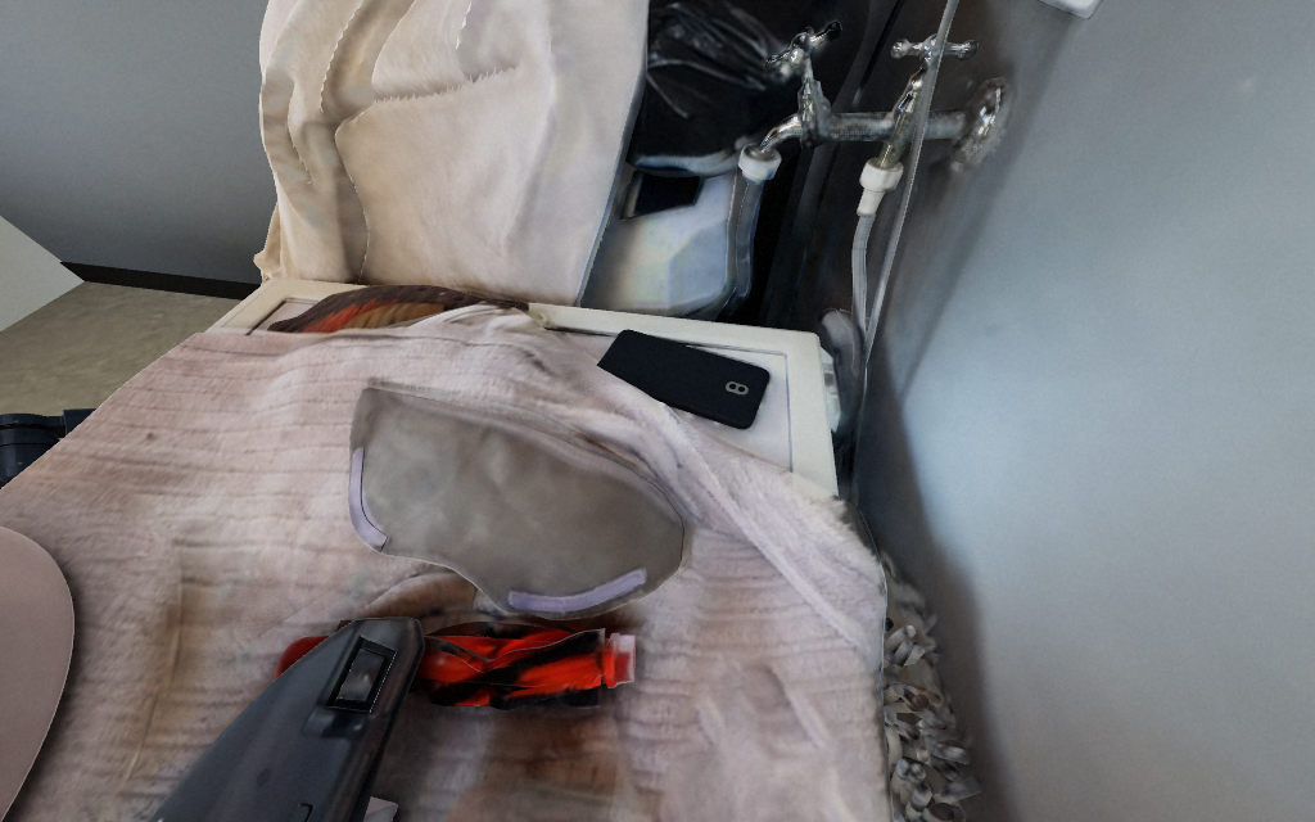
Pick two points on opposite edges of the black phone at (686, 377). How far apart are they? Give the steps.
Real size ≈ 14.9 cm
Edge pixels: (606, 351), (760, 401)
Size in pixels = √((760 - 606)² + (401 - 351)²) = 162 px
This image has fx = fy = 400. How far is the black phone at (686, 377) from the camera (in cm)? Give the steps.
Distance = focal length × real size / size in pixels = 400 × 14.9 / 162 = 36.8 cm
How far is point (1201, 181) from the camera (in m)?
0.163
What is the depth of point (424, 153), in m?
0.389
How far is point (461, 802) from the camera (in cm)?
19.5
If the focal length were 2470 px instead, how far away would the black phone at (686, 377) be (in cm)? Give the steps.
Distance = focal length × real size / size in pixels = 2470 × 14.9 / 162 = 227.2 cm
